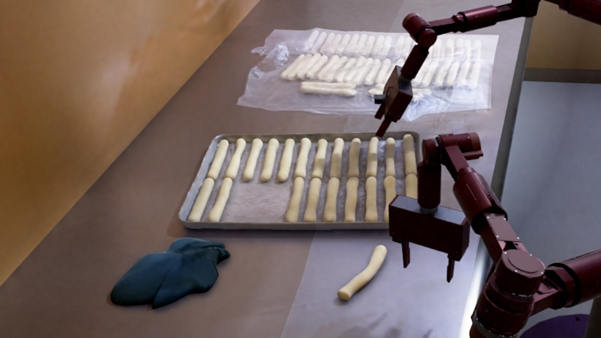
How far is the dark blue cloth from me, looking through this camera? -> It's 1.57m away.
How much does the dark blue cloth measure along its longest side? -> Somewhere around 0.30m.
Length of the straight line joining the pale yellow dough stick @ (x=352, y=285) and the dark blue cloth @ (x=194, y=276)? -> They're about 0.38m apart.
